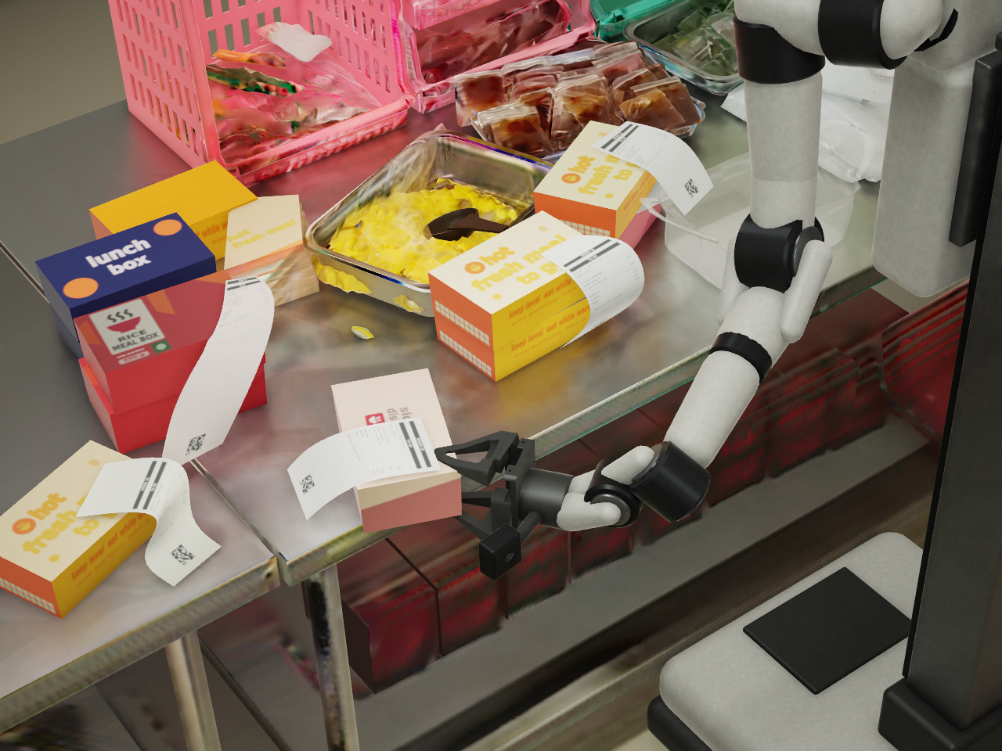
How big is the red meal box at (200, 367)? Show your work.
Real size: about 17.8 cm
Opposite edges: (106, 398), (266, 346)
Size in pixels = sqrt((266 - 106)^2 + (398 - 346)^2) = 168 px
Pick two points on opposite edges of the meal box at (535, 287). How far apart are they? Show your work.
Real size: about 21.4 cm
Opposite edges: (460, 328), (622, 241)
Size in pixels = sqrt((622 - 460)^2 + (328 - 241)^2) = 184 px
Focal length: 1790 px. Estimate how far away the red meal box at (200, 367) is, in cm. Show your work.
Distance = focal length * real size / size in pixels = 1790 * 17.8 / 168 = 189.7 cm
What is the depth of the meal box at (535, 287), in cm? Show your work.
Distance = focal length * real size / size in pixels = 1790 * 21.4 / 184 = 208.2 cm
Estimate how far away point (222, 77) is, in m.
2.451
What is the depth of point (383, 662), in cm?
244.2
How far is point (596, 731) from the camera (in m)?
2.647
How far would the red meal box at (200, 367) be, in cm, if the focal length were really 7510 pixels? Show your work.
Distance = focal length * real size / size in pixels = 7510 * 17.8 / 168 = 795.7 cm
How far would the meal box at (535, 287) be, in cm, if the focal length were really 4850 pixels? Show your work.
Distance = focal length * real size / size in pixels = 4850 * 21.4 / 184 = 564.1 cm
